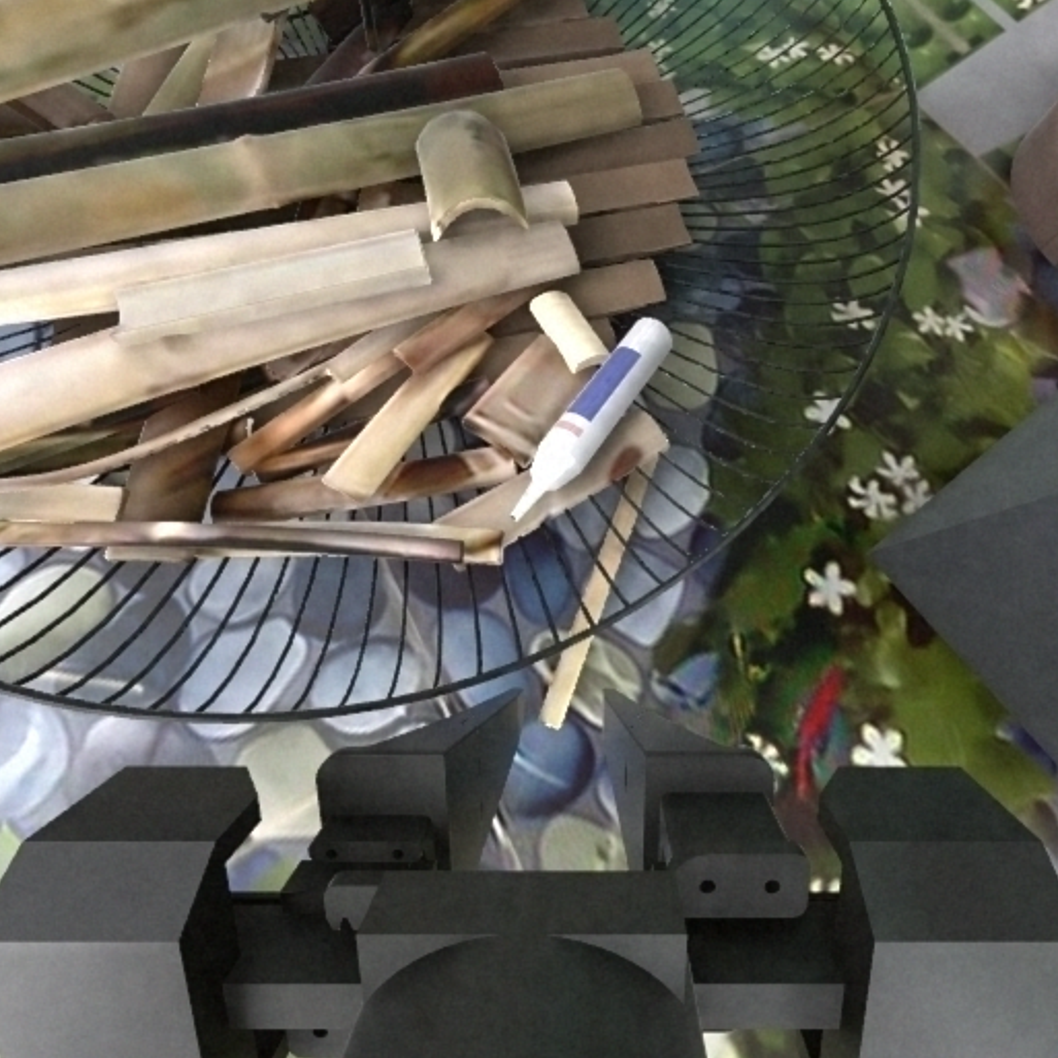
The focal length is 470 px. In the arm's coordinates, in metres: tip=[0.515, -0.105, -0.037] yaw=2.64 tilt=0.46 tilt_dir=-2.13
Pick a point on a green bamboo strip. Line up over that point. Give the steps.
Green bamboo strip: pixel (5, 67)
Spot straight below the gripper: (564, 694)
Gap right in the picture ≈ -0.216 m
Gap up in the picture ≈ 0.232 m
Picture right, in the arm's axes = (cos(yaw), sin(yaw)) = (cos(2.64), sin(2.64)) = (-0.877, 0.481)
Picture up, in the arm's axes = (-sin(yaw), cos(yaw)) = (-0.481, -0.877)
Move = gap right × picture right + gap up × picture up = -0.216 × (-0.877, 0.481) + 0.232 × (-0.481, -0.877) = (0.078, -0.307) m
New position = tip + move = (0.515, -0.105) + (0.078, -0.307) = (0.593, -0.412) m
Length of the move = √(0.078² + (-0.307)²) = 0.317 m
Lined up to begin with (within 0.02 m)? 0.317 ≥ 0.02, so no
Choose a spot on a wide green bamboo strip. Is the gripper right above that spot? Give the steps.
Wide green bamboo strip: pixel (312, 172)
Spot straight below the gripper: (564, 694)
Gap right in the picture ≈ -0.108 m
Gap up in the picture ≈ 0.210 m
Picture right, in the arm's axes = (cos(yaw), sin(yaw)) = (cos(2.64), sin(2.64)) = (-0.877, 0.481)
Picture up, in the arm's axes = (-sin(yaw), cos(yaw)) = (-0.481, -0.877)
Move = gap right × picture right + gap up × picture up = -0.108 × (-0.877, 0.481) + 0.210 × (-0.481, -0.877) = (-0.006, -0.236) m
New position = tip + move = (0.515, -0.105) + (-0.006, -0.236) = (0.509, -0.341) m
Length of the move = √((-0.006)² + (-0.236)²) = 0.236 m
Lined up (within 0.02 m)? 0.236 ≥ 0.02, so no
